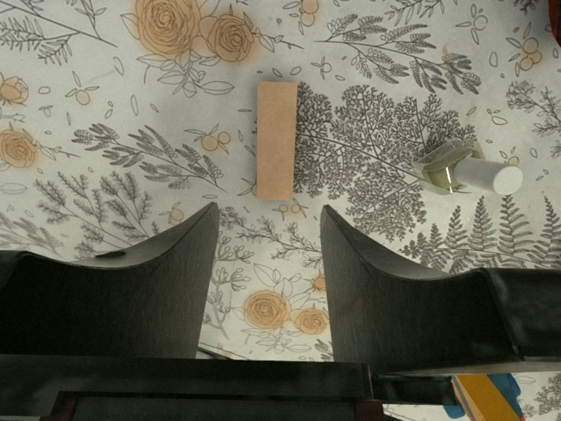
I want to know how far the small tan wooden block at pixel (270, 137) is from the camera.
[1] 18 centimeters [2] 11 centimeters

1

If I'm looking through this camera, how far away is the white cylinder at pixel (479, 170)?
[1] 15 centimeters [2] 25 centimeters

1

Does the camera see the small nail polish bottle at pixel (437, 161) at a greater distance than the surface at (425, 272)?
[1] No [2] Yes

2

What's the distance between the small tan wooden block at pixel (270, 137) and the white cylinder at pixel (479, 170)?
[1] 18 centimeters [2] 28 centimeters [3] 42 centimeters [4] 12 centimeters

4

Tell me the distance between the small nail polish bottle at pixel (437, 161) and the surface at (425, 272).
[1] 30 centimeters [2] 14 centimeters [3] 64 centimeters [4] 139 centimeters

2

